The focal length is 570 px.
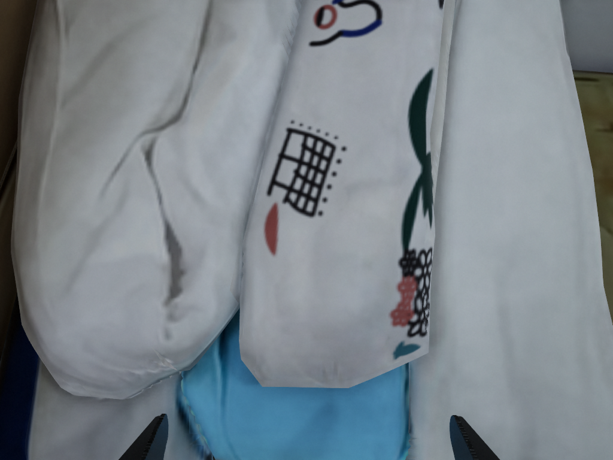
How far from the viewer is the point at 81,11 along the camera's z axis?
20.6cm

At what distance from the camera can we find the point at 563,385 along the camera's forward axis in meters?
0.199

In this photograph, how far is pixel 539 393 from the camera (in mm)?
199

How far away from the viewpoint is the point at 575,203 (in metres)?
0.223

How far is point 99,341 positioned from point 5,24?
0.394ft

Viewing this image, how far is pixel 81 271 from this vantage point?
0.176 metres

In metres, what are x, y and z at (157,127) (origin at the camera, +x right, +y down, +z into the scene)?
(-0.052, -0.036, 0.200)

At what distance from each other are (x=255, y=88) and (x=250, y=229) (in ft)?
0.169

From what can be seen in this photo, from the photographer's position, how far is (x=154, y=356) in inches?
6.85

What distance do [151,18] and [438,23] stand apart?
4.20 inches

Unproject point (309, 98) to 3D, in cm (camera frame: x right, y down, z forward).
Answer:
(0.1, -4.7, 20.3)

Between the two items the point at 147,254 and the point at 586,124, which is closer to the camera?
the point at 147,254

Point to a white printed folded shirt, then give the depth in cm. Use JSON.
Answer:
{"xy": [355, 79], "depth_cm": 20.2}

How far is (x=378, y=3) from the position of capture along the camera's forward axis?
20.8 centimetres

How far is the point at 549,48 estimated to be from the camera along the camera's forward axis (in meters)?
0.254

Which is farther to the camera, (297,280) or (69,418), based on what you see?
(69,418)

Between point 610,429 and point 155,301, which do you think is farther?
point 610,429

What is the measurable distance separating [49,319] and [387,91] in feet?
0.433
